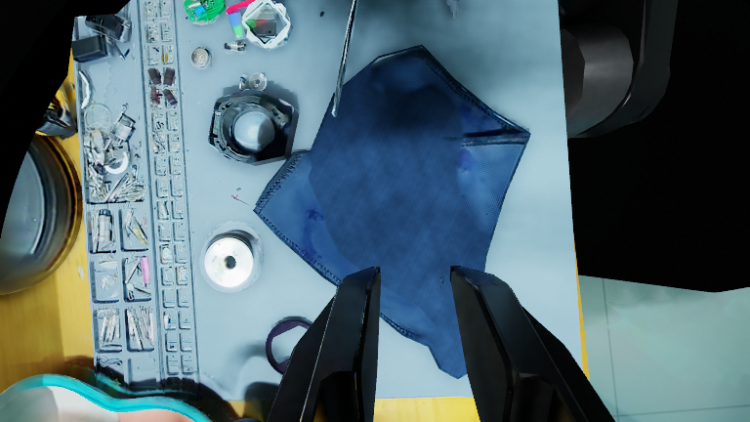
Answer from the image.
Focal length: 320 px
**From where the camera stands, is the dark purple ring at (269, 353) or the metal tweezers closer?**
Pretty sure it's the metal tweezers.

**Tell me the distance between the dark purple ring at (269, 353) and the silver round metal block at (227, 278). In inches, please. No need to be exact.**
I get 2 inches.

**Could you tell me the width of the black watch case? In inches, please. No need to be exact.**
Close to 2 inches.

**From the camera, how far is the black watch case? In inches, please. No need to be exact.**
I'd estimate 7 inches.

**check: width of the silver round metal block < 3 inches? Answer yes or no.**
yes

